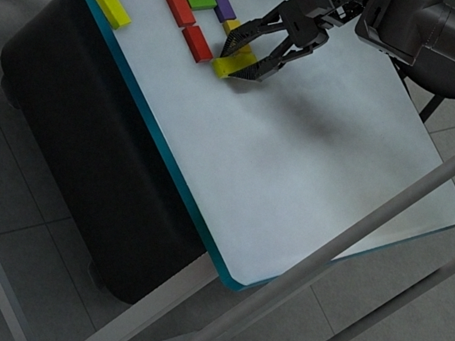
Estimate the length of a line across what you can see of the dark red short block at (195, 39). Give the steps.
Actual size ≈ 6.4 cm
Edge pixels: (189, 26), (205, 62)
Size in pixels = √((205 - 189)² + (62 - 26)²) = 39 px
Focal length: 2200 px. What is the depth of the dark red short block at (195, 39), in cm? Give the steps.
Distance = focal length × actual size / size in pixels = 2200 × 6.4 / 39 = 361.0 cm
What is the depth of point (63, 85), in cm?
406.3
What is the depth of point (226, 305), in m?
4.413
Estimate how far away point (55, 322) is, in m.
4.104
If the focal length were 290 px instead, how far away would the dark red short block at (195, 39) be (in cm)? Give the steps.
Distance = focal length × actual size / size in pixels = 290 × 6.4 / 39 = 47.6 cm
